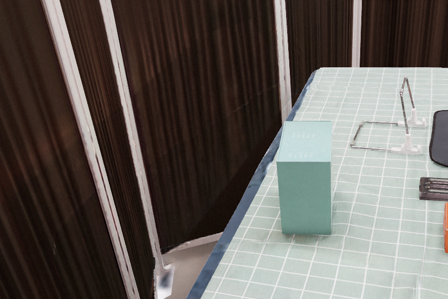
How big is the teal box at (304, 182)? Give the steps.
True span ≈ 22.3 cm
Edges: (304, 121), (304, 234)
Apparent span = 234 - 121 = 113 px
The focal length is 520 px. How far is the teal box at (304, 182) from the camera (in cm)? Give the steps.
Distance = focal length · true span / apparent span = 520 · 22.3 / 113 = 102.6 cm
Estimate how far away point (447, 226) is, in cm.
89.1
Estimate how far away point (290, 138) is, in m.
0.981
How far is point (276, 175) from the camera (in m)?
1.182
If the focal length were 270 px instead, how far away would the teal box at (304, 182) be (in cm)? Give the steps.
Distance = focal length · true span / apparent span = 270 · 22.3 / 113 = 53.3 cm
